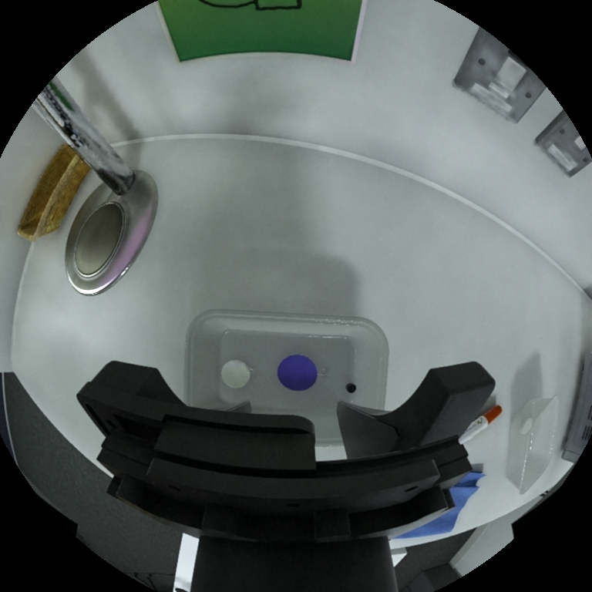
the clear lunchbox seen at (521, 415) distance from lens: 7.5in
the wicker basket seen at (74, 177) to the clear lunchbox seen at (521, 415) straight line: 35.6in
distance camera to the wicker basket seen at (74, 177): 9.5in
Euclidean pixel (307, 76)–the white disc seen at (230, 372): 12.9in
